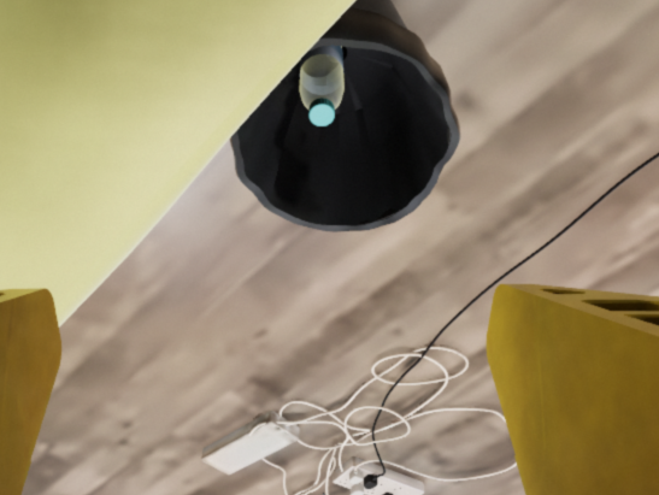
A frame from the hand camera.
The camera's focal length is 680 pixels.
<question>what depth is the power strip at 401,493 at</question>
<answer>1.79 metres</answer>
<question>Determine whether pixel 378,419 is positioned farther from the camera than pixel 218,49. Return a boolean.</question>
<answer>true</answer>
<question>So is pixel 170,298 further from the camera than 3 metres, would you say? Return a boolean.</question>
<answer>false</answer>
